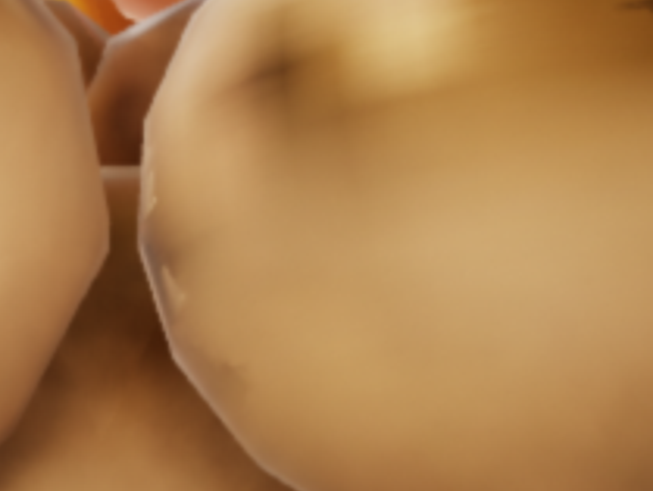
<question>Need to know if the surface at (576, 361) is further from the camera than the surface at (82, 101).
(A) No
(B) Yes</question>
<answer>A</answer>
<question>Tell me how far into the scene the surface at (42, 42) sits, measured from the camera.
(A) 0.111 m
(B) 0.194 m
(C) 0.063 m
(D) 0.036 m</question>
<answer>A</answer>
<question>How far away from the viewer does the surface at (270, 220) sit?
(A) 0.166 m
(B) 0.094 m</question>
<answer>B</answer>
<question>how far away is the surface at (167, 267) from the camera in this shot
(A) 0.172 m
(B) 0.103 m</question>
<answer>B</answer>
